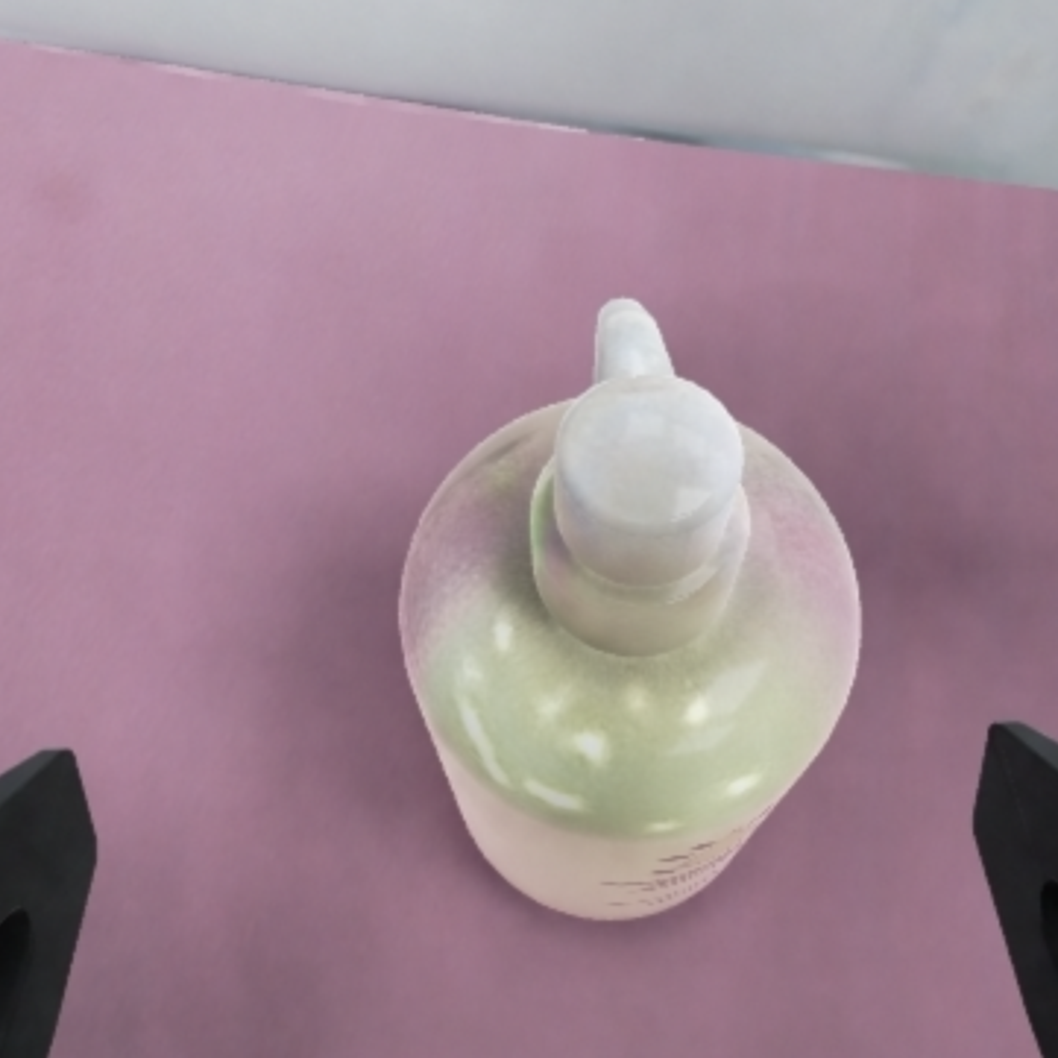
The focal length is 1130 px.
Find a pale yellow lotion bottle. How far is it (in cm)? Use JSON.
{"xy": [634, 657], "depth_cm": 17.5}
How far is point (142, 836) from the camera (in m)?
0.295
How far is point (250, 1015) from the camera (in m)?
0.274
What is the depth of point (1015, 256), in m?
0.377
